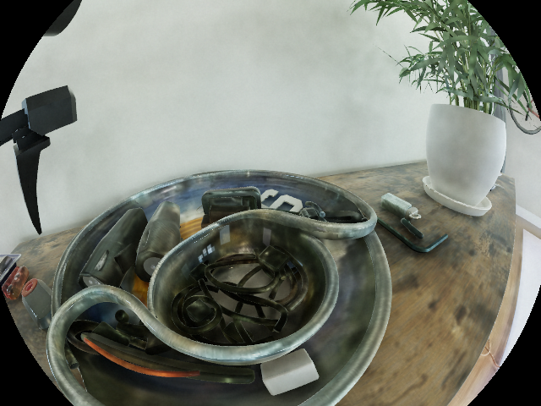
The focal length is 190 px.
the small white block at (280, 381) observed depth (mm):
52
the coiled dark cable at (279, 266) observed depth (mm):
120
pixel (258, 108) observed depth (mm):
281
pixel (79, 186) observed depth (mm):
209
